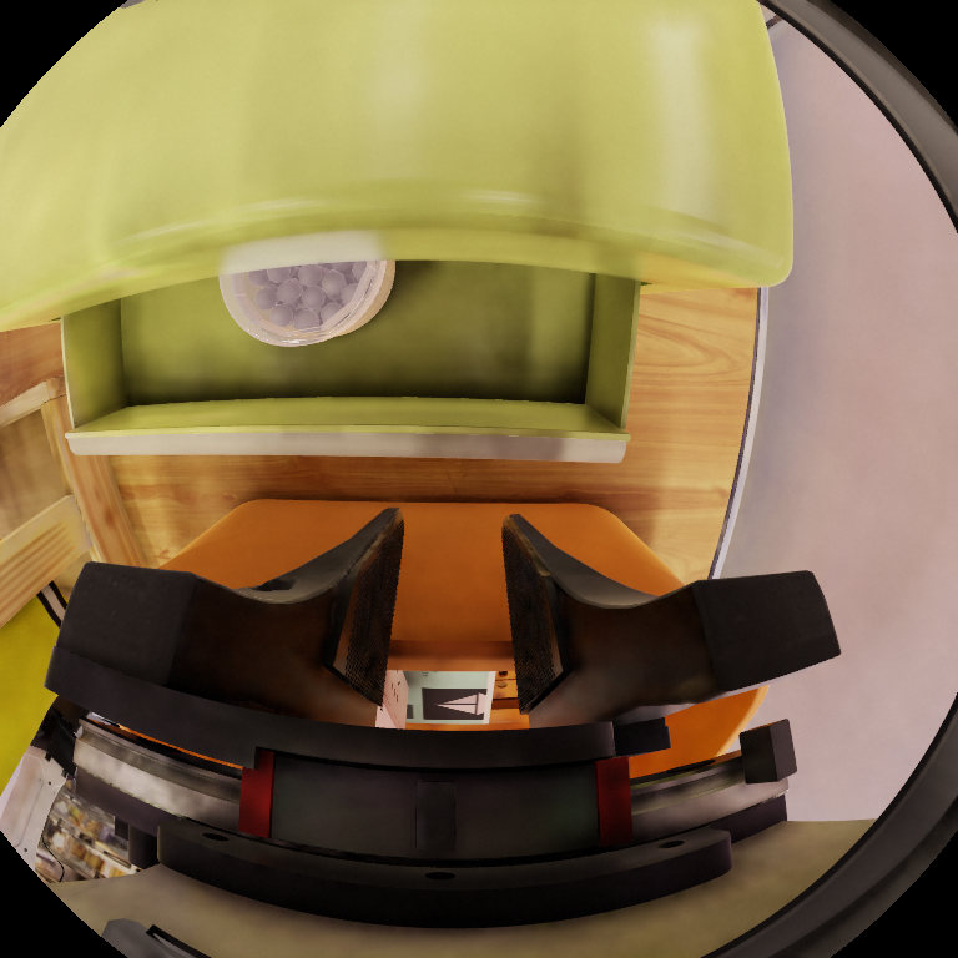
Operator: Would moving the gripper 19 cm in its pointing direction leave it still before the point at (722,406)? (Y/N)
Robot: N
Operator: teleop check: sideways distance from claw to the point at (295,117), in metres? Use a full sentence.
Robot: The left-right offset of the point at (295,117) with respect to the end effector is 0.027 m to the left.
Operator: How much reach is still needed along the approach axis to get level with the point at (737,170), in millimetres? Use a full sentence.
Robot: To be level with the point at (737,170), the gripper must still advance 6 mm.
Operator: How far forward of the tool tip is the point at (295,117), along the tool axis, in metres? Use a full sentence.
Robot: In the pointing direction, the distance still to close between the jaws and the point at (295,117) is 0.007 m.
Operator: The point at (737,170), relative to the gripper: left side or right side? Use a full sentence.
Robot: Relative to my fingers, the point at (737,170) is on my right.
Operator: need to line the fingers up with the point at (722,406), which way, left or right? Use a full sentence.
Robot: The point at (722,406) lies to the gripper's right.
